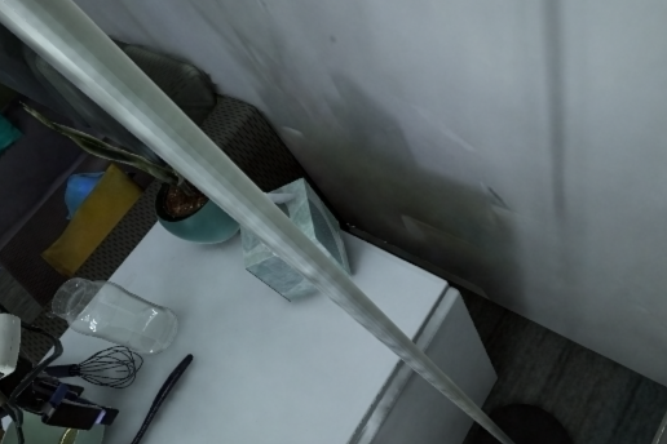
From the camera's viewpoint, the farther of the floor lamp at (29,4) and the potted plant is the potted plant.
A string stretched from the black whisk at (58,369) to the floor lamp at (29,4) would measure 869mm.
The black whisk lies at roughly 775mm from the camera.
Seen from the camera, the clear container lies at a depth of 689mm.
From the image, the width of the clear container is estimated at 83mm.
